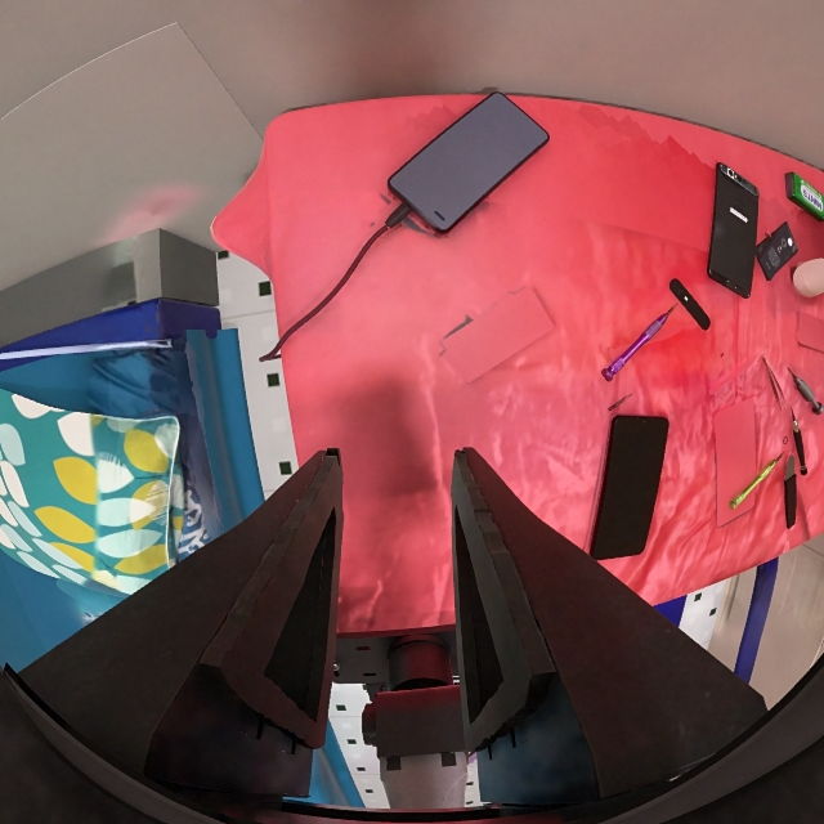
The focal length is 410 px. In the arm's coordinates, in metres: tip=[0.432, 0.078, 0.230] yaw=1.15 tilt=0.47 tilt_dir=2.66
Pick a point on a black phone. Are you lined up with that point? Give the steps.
Black phone: pixel (613, 519)
Spot straight below the gripper: (398, 373)
Error right in the image: about 0.225 m
Error up in the image: about -0.148 m
Image right, in the arm's axes = (cos(yaw), sin(yaw)) = (cos(1.15), sin(1.15)) = (0.408, 0.913)
Image up, in the arm's axes = (-sin(yaw), cos(yaw)) = (-0.913, 0.408)
Move = error right * image right + error up * image up = 0.225 * (0.408, 0.913) + (-0.148) * (-0.913, 0.408) = (0.227, 0.145) m
Goal = tip + move = (0.432, 0.078) + (0.227, 0.145) = (0.659, 0.223) m
Length of the move = sqrt(0.227^2 + 0.145^2) = 0.269 m
Lined up (within 0.02 m)? 0.269 >= 0.02, so no
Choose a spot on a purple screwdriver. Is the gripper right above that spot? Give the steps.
Purple screwdriver: pixel (646, 336)
Spot straight below the gripper: (398, 373)
Error right in the image: about 0.248 m
Error up in the image: about 0.043 m
Image right, in the arm's axes = (cos(yaw), sin(yaw)) = (cos(1.15), sin(1.15)) = (0.408, 0.913)
Image up, in the arm's axes = (-sin(yaw), cos(yaw)) = (-0.913, 0.408)
Move = error right * image right + error up * image up = 0.248 * (0.408, 0.913) + 0.043 * (-0.913, 0.408) = (0.062, 0.244) m
Goal = tip + move = (0.432, 0.078) + (0.062, 0.244) = (0.494, 0.322) m
Length of the move = sqrt(0.062^2 + 0.244^2) = 0.252 m
Lined up (within 0.02 m)? 0.252 >= 0.02, so no
